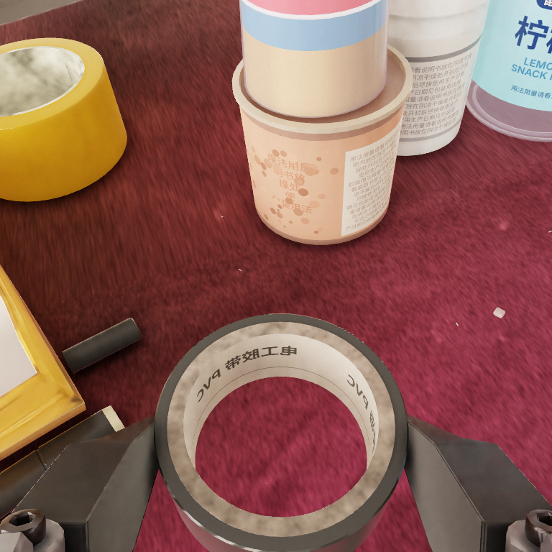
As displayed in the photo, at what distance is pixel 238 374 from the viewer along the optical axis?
14.8 centimetres

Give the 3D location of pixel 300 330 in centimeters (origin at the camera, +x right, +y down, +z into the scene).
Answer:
(0.6, 1.4, 14.0)

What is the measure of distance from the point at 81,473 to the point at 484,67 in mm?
342

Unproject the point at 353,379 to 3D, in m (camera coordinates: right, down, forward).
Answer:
(0.019, 0.026, 0.138)

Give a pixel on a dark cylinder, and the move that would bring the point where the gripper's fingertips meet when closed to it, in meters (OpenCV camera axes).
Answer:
(85, 348), offset (-0.092, -0.002, 0.123)

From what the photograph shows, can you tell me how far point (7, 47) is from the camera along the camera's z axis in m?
0.37

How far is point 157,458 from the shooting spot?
0.12 meters

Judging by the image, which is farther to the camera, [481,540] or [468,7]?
[468,7]

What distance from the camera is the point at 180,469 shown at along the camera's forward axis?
11.8cm

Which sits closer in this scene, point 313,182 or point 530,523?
point 530,523

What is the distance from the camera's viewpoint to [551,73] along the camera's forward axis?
31.9 centimetres

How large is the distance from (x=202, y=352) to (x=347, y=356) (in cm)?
3.5

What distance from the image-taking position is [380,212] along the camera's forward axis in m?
0.31

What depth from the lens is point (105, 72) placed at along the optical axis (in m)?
0.35

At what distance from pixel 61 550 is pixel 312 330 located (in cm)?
7.9

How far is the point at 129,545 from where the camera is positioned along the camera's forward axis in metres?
0.10

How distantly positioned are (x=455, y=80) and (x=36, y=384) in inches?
10.65

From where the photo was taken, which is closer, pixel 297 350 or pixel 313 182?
pixel 297 350
